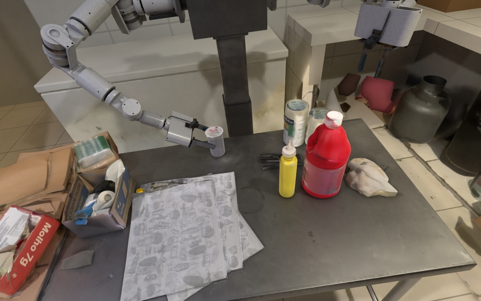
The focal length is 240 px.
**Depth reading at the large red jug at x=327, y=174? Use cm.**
75.7

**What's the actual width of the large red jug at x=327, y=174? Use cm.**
12.6

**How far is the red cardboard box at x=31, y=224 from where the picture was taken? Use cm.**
72.1

